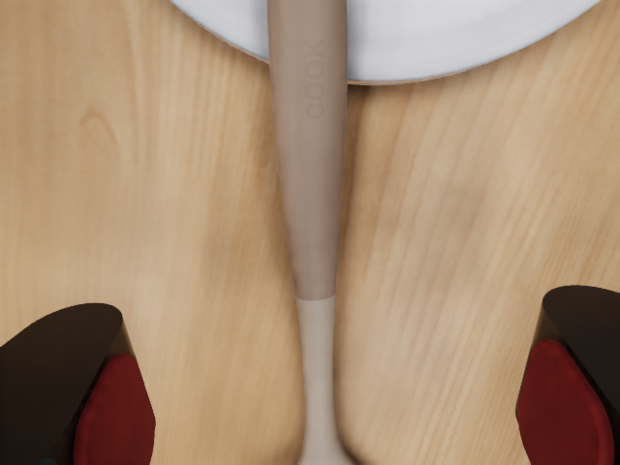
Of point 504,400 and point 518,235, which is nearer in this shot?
point 518,235

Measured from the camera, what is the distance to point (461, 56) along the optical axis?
0.406 feet

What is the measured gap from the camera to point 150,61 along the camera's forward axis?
139mm

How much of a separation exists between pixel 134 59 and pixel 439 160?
11.5cm

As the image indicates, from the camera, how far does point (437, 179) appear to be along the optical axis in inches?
5.79

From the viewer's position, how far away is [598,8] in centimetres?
13.0

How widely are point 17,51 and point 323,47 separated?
0.366ft

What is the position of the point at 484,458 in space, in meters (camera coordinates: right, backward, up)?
(0.080, -0.182, -0.104)

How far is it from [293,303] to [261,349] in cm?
2.6

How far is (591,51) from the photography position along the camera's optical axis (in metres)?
0.134

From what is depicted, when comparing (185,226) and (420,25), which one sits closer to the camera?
(420,25)

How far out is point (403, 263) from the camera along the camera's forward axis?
6.16 inches

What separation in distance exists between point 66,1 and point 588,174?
0.194m

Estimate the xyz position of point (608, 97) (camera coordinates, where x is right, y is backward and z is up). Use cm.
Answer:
(10.4, -13.8, 4.7)

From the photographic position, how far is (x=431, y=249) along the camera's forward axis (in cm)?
15.5

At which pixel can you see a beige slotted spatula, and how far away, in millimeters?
[316,85], 111 millimeters

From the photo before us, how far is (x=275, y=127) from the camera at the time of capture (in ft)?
0.393

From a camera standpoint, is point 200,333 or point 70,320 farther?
point 200,333
